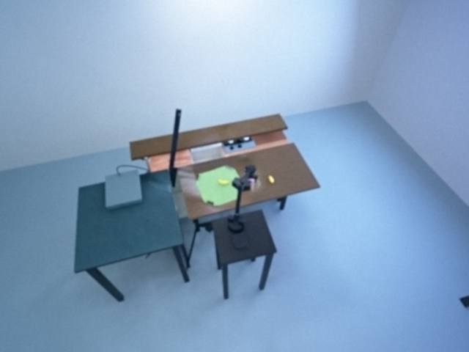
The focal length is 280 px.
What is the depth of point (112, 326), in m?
2.088
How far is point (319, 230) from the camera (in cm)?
259.9
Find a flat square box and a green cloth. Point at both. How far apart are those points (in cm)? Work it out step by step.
Flat square box: at (125, 186), depth ≈ 192.4 cm
Green cloth: at (218, 196), depth ≈ 192.9 cm
Difference in the image plane ≈ 62.8 cm
Depth difference = 192.9 − 192.4 = 0.5 cm
Total distance = √(difference in the image plane² + depth difference²) = √(62.8² + 0.5²) = 62.8 cm
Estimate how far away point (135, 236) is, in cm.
174.1
